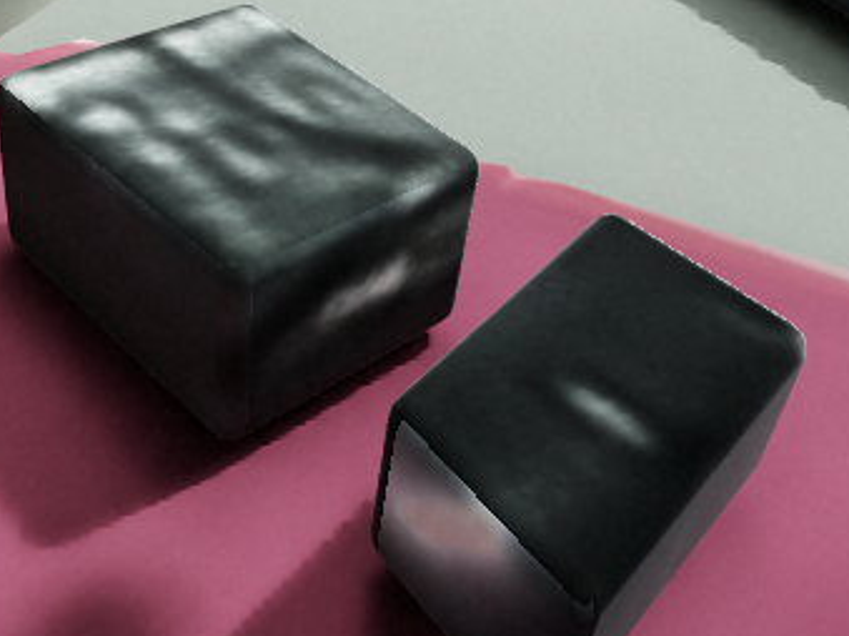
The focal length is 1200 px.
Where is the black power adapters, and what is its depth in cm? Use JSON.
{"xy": [209, 209], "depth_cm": 16.3}
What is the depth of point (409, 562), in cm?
15.0
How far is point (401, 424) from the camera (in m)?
0.143
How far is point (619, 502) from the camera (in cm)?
13.4
